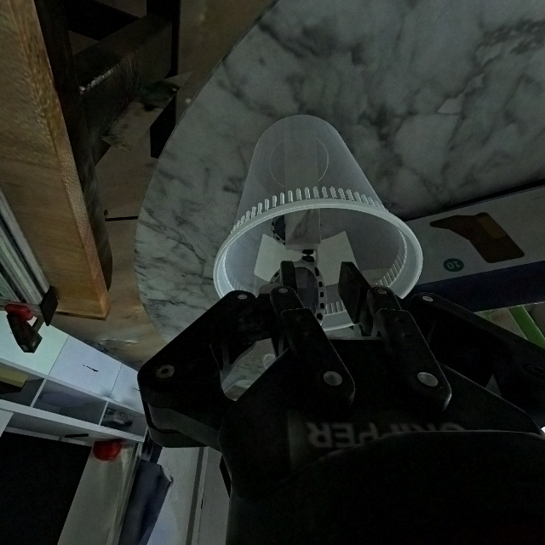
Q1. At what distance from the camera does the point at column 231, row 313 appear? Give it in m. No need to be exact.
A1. 0.11 m

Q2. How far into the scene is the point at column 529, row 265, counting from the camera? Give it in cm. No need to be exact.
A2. 21 cm

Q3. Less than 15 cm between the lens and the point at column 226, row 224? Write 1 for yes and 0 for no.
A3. 0

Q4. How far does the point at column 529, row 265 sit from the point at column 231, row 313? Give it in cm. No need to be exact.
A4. 24 cm

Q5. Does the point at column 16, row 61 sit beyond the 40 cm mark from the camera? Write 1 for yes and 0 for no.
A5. 0

